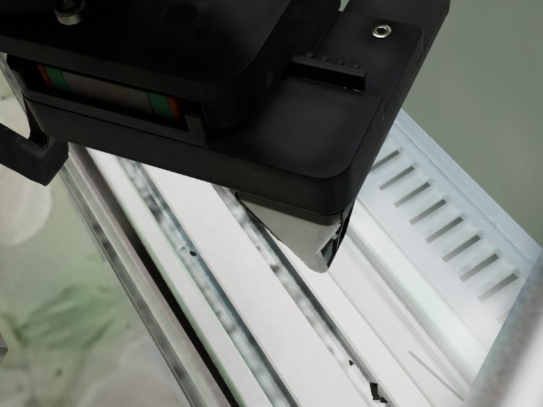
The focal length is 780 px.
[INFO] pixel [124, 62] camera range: 13.3 cm
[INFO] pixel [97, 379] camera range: 31.9 cm
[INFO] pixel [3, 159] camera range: 22.8 cm
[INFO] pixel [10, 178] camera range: 38.6 cm
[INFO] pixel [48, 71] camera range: 14.7 cm
